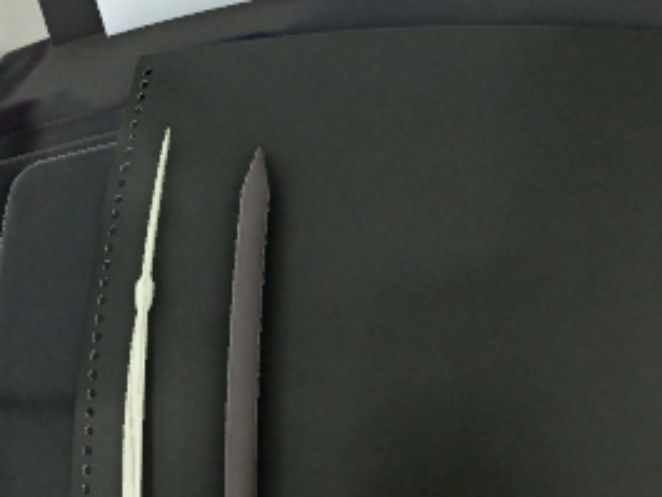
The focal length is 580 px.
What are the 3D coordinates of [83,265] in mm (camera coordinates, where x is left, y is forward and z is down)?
(84, 185, 5)

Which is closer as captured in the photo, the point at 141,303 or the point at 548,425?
the point at 548,425

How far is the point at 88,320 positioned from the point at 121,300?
0.044ft

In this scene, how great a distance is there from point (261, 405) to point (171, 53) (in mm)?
136

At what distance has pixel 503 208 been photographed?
163 millimetres

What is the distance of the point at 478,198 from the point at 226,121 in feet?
0.289

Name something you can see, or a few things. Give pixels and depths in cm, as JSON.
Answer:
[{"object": "long thin white strip", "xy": [131, 448], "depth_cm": 15.5}]

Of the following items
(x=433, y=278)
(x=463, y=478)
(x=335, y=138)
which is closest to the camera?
(x=463, y=478)

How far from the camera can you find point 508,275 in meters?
0.156

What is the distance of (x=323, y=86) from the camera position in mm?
190

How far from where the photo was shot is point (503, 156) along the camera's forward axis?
16.9 cm

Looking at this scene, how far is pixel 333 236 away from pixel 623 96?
10.6 cm

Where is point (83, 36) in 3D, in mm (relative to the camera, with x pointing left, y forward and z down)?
(111, 230, -94)

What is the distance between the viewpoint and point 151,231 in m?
0.178

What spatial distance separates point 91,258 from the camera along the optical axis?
185mm

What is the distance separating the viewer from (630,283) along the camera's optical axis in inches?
5.84

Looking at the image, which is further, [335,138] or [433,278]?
[335,138]

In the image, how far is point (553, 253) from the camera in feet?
0.511
